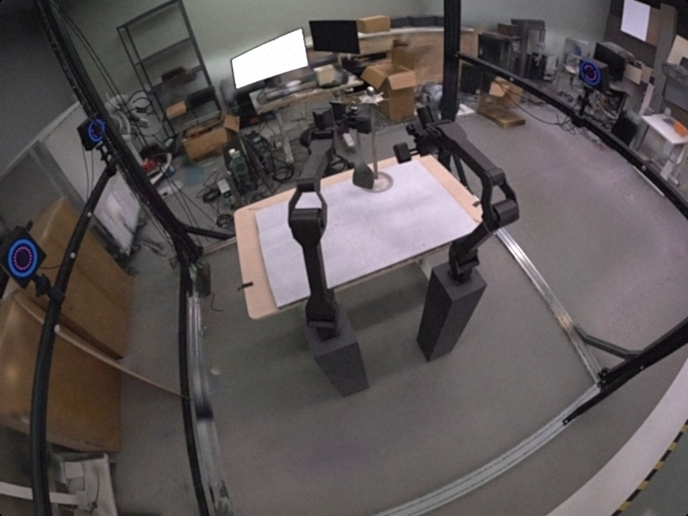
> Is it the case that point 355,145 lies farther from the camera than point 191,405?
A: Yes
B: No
A
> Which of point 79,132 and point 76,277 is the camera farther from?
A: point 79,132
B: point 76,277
B
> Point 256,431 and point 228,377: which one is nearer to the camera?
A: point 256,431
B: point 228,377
A
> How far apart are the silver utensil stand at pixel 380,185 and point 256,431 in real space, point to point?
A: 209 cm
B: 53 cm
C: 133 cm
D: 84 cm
C
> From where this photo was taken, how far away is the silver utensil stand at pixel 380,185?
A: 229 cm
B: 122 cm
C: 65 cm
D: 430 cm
B
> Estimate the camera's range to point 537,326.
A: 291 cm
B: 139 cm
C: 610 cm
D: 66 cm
B
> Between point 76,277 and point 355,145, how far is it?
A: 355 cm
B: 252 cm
B
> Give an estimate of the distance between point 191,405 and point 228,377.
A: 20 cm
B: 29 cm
B
